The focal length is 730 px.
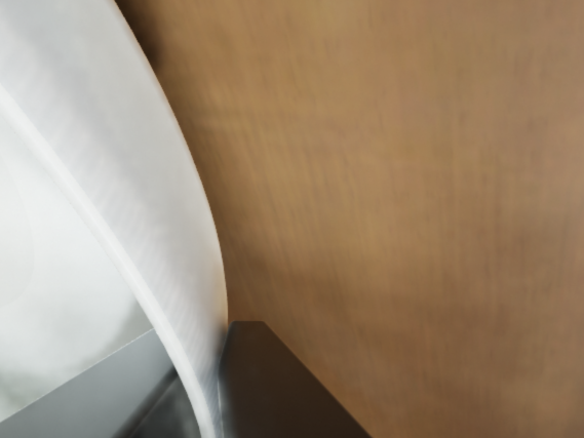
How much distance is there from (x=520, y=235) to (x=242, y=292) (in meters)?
0.056

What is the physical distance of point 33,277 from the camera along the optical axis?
111mm

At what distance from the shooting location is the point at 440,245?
0.105 metres

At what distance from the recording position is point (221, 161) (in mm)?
109

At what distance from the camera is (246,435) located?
0.050 meters

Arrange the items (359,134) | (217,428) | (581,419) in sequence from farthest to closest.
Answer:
(581,419), (359,134), (217,428)

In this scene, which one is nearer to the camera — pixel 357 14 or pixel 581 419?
pixel 357 14

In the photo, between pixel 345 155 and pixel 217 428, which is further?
pixel 345 155

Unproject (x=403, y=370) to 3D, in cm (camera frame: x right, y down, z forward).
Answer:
(2.1, 2.9, 13.7)

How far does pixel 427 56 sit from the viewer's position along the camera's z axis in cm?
8.2

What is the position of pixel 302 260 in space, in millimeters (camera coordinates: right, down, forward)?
(2, 7, 121)

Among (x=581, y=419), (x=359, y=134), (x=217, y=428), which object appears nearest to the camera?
(x=217, y=428)

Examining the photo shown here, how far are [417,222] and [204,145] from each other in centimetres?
3.3

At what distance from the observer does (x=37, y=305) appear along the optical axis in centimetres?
11.9

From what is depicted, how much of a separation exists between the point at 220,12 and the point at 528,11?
0.035 meters

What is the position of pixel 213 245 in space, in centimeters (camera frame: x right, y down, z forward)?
(-0.8, 0.3, 7.3)

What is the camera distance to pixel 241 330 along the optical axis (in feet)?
0.245

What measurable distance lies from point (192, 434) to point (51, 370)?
0.262ft

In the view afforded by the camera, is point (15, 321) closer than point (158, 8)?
No

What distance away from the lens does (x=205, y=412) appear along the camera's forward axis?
0.219 feet

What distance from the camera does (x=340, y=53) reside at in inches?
3.37

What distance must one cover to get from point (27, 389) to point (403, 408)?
79 millimetres

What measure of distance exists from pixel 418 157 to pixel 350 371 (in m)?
0.064
